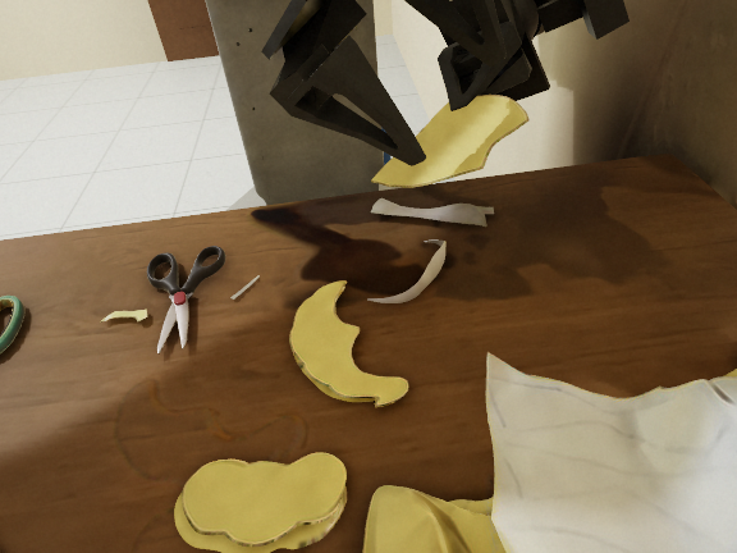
When you look at this photo, can you tell me which of the two, the white paper strip seen at x=454, y=211 or the cloud shaped cutout seen at x=193, y=539, is positioned farther away from the camera that took it?
=> The white paper strip.
how far away is the white paper strip seen at x=454, y=211 from the long curled white offcut seen at x=433, y=273
=> Approximately 9.3 cm.
What depth would a depth sensor at the camera report for the spot at pixel x=427, y=77?
=> Approximately 215.1 cm.
How far are the spot at pixel x=320, y=357 and the cloud shaped cutout seen at x=193, y=539 from each other?
=> Approximately 14.5 cm.
How far into the scene is the black handled scissors seen at x=178, y=304, counting from the camera?
=> Approximately 44.2 cm.
